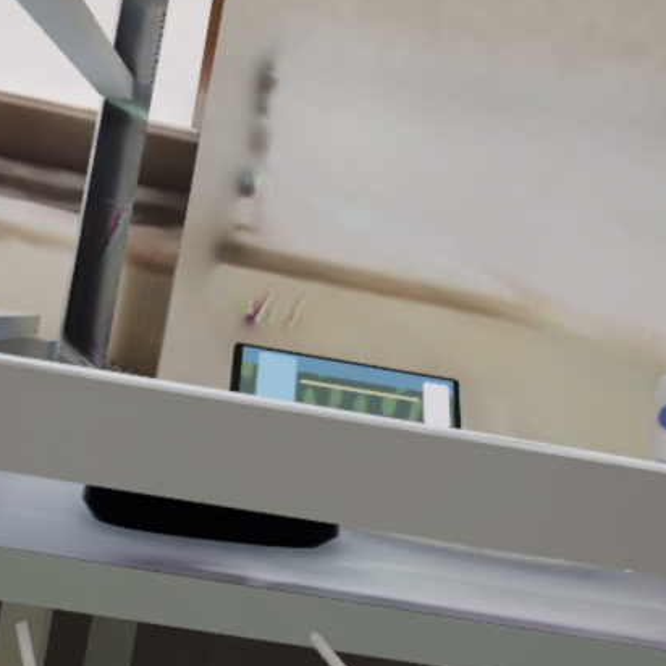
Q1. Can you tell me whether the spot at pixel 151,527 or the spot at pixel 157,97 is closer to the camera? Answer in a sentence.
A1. Out of the spot at pixel 151,527 and the spot at pixel 157,97, closest to the camera is the spot at pixel 151,527.

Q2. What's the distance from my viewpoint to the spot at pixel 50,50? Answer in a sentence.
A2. The z-distance from the camera to the spot at pixel 50,50 is 84.3 centimetres.

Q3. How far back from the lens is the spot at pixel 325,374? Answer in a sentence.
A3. The z-distance from the camera to the spot at pixel 325,374 is 70.3 centimetres.

